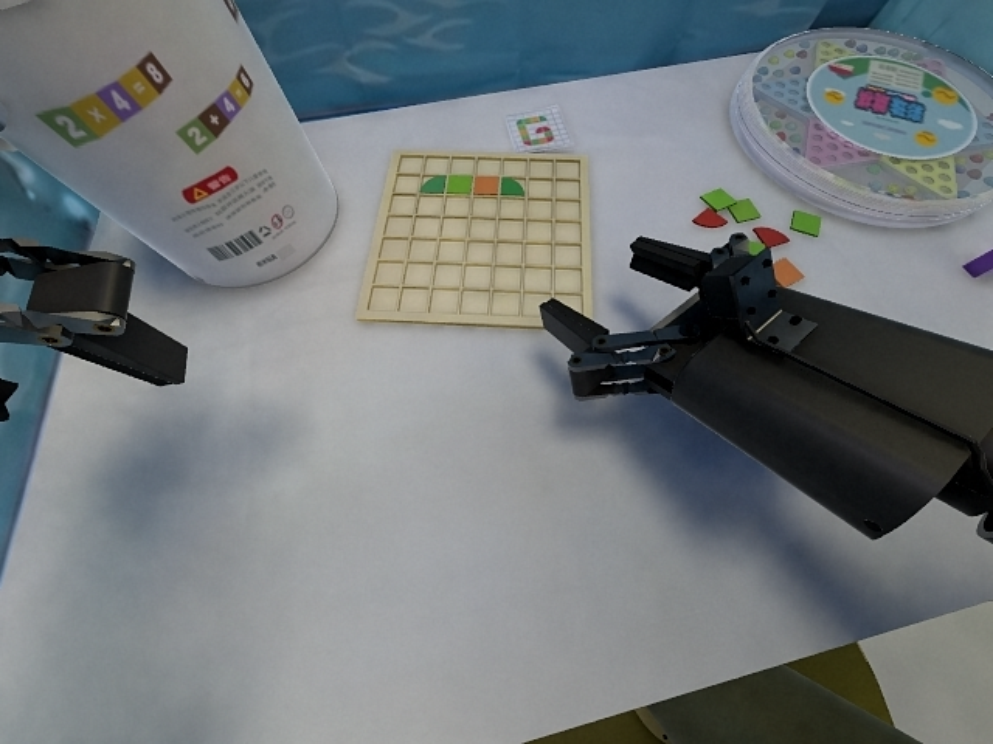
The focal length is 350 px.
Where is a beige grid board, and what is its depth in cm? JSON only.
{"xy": [427, 272], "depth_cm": 34.6}
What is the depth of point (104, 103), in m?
0.196
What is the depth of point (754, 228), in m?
0.358
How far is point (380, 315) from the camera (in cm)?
32.7
